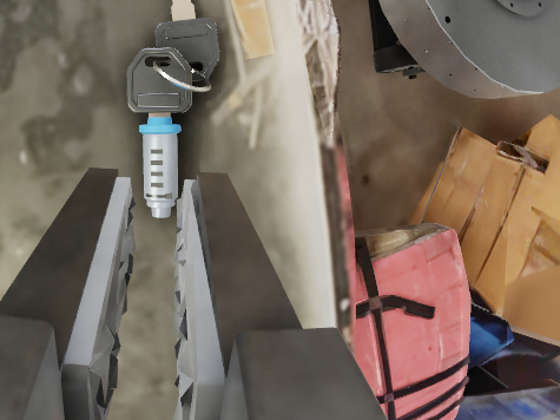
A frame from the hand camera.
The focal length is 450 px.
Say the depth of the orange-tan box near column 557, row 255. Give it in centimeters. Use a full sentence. Looking through the camera, the orange-tan box near column 557, row 255 is about 103.5 cm away.
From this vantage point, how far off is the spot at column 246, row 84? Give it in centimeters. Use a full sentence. From the lens, the spot at column 246, row 84 is about 16.9 cm away.
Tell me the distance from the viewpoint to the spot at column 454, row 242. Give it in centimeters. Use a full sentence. The image puts the spot at column 454, row 242 at a depth of 53.7 cm.
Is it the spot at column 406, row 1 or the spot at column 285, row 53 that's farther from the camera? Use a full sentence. Between the spot at column 406, row 1 and the spot at column 285, row 53, the object deeper in the scene is the spot at column 406, row 1.
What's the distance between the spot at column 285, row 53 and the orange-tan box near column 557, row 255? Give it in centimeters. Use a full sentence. The vector from the spot at column 285, row 53 to the orange-tan box near column 557, row 255 has a length of 115.0 cm.
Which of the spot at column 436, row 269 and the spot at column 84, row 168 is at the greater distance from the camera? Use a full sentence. Measured from the camera, the farther of the spot at column 436, row 269 and the spot at column 84, row 168 is the spot at column 436, row 269.
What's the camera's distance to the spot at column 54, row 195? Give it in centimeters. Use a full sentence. From where the picture was taken, the spot at column 54, row 195 is about 15.7 cm away.
